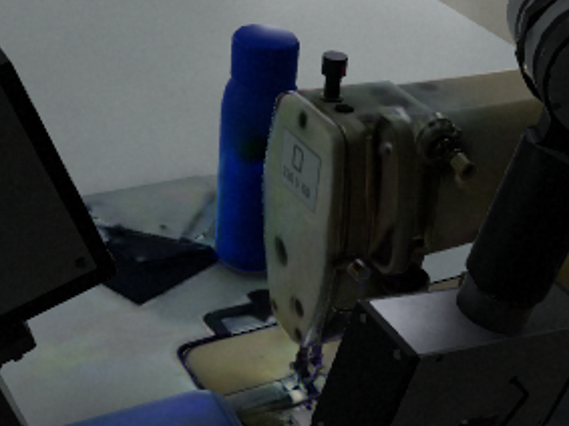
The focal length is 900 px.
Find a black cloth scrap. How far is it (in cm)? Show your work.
Location: (171, 250)
Opposite edges: (108, 239), (206, 254)
Apparent span = sqrt((206 - 108)^2 + (254 - 239)^2) = 99 px
Real span ≈ 8.2 cm
Distance from the camera = focal length * real span / apparent span = 900 * 8.2 / 99 = 74.5 cm
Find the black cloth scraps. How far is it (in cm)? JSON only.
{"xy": [147, 282], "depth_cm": 72.2}
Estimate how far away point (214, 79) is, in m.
1.06
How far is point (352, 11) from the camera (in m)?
1.33
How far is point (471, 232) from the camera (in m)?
0.56
